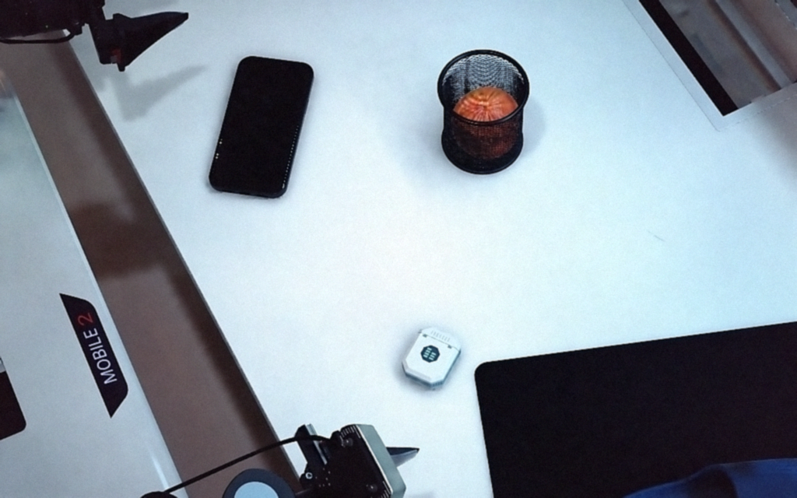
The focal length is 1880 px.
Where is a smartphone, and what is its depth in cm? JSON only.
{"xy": [244, 165], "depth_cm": 192.0}
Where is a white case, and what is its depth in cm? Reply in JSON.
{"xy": [437, 348], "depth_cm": 179.7}
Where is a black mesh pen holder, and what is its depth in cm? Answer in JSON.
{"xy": [483, 167], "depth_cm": 190.8}
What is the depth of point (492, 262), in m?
1.866
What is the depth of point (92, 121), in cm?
286.6
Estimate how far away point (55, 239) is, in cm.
189.5
